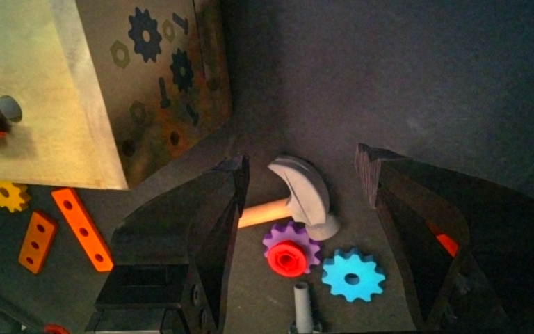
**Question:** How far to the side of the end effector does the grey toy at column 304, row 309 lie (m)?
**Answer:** Close to 0.018 m right.

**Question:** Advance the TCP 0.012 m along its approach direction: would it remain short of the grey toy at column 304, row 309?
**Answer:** Yes.

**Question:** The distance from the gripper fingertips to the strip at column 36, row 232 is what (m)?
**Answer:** 0.385 m.

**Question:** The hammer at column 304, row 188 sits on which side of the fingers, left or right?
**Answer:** Easy: right.

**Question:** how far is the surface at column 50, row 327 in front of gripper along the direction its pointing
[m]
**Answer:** Estimated 0.013 m.

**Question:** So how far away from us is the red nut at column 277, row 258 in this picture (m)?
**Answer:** The red nut at column 277, row 258 sits about 0.269 m away.

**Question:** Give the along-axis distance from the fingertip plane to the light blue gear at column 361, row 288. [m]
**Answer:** 0.030 m more.

